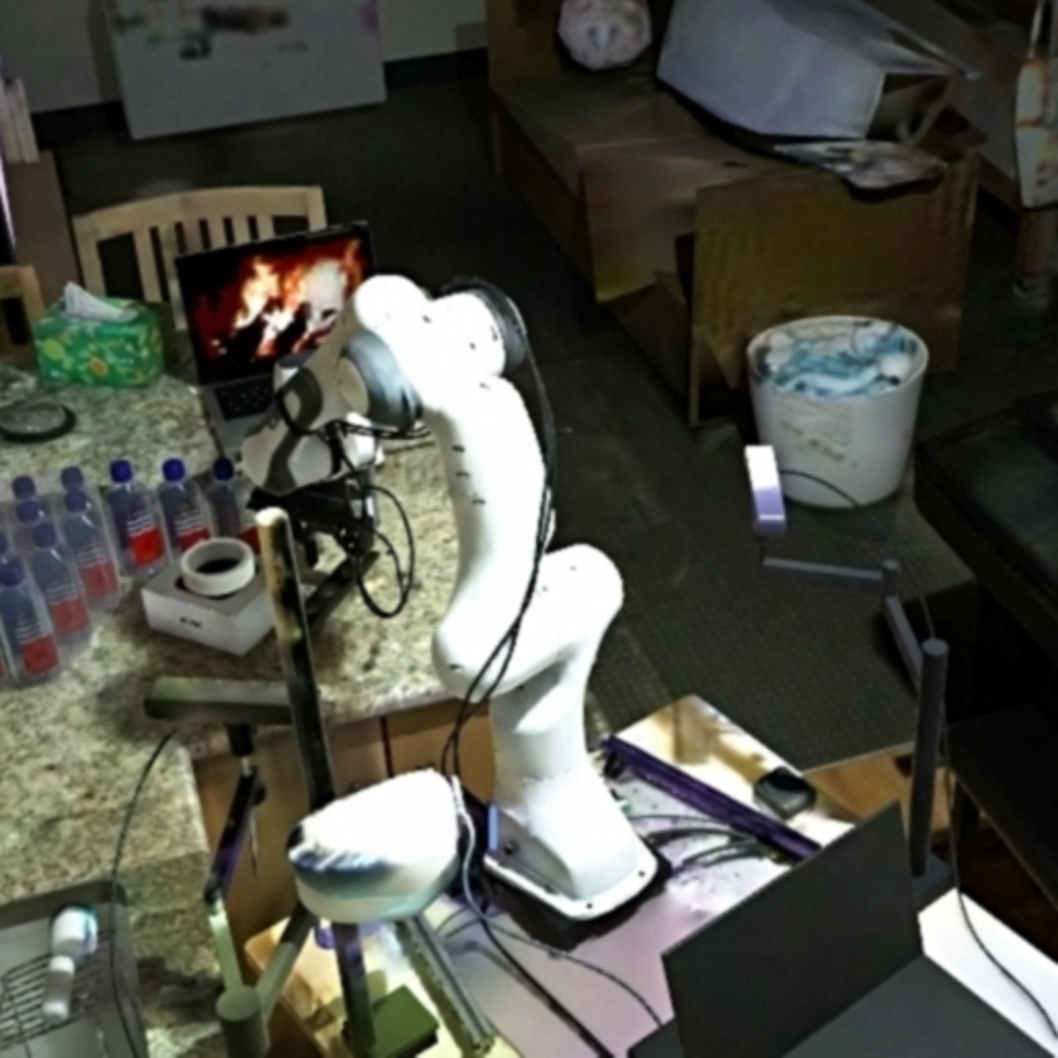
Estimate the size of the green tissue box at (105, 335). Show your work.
Real size ≈ 22.7 cm
Edges: (31, 329), (176, 342)
Size in pixels = √((176 - 31)² + (342 - 329)²) = 146 px
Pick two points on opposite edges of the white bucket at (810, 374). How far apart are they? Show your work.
Real size ≈ 39.6 cm
Edges: (750, 388), (913, 421)
Size in pixels = √((913 - 750)² + (421 - 388)²) = 166 px
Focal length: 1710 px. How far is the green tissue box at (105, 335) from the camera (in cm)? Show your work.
Distance = focal length × real size / size in pixels = 1710 × 22.7 / 146 = 265.9 cm
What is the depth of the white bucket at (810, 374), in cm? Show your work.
Distance = focal length × real size / size in pixels = 1710 × 39.6 / 166 = 407.9 cm
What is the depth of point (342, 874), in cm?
162.4
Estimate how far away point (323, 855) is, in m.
1.629
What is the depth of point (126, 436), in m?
2.639
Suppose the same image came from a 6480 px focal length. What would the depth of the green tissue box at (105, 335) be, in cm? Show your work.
Distance = focal length × real size / size in pixels = 6480 × 22.7 / 146 = 1007.5 cm
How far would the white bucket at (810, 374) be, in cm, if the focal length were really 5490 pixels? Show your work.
Distance = focal length × real size / size in pixels = 5490 × 39.6 / 166 = 1309.7 cm
